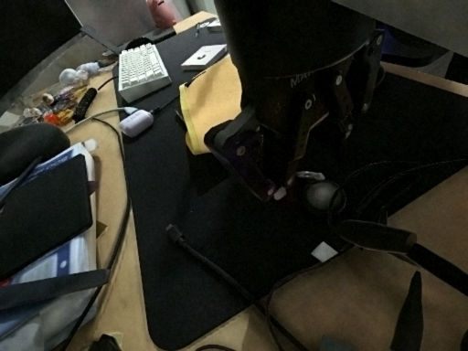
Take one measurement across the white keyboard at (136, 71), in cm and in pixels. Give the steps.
True size ≈ 12.8 cm
Edges: (118, 80), (161, 60)
Size in the image = sqrt((161 - 118)^2 + (80 - 60)^2) = 47 px
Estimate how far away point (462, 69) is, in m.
1.081
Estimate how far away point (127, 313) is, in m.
0.225
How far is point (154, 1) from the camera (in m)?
0.833
